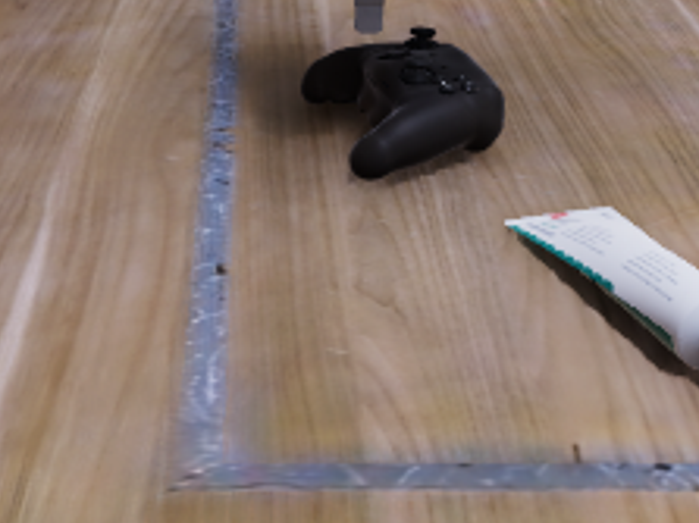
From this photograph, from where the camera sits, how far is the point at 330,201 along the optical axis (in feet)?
2.76

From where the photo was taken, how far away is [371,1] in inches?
34.67

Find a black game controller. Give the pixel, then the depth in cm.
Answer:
(440, 95), 87.3 cm

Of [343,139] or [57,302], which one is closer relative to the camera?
[57,302]

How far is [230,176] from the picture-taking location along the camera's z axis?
873mm

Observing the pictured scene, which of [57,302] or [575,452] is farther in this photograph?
[57,302]

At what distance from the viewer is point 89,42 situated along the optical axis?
1.10 metres

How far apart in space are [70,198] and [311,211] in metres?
0.15

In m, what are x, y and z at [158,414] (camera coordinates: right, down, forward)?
(-0.087, 0.070, 0.644)

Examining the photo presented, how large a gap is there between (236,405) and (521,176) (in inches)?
11.54

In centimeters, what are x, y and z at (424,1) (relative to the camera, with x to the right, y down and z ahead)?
(6.2, -21.6, 117.9)

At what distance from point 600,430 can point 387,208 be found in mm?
237

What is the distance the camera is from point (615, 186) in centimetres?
85.9

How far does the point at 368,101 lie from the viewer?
3.040 ft

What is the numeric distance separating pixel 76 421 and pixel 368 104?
361 millimetres

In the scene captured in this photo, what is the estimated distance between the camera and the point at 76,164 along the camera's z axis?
891mm

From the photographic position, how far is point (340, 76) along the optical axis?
0.95m

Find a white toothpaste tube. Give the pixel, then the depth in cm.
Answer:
(619, 258), 72.4 cm
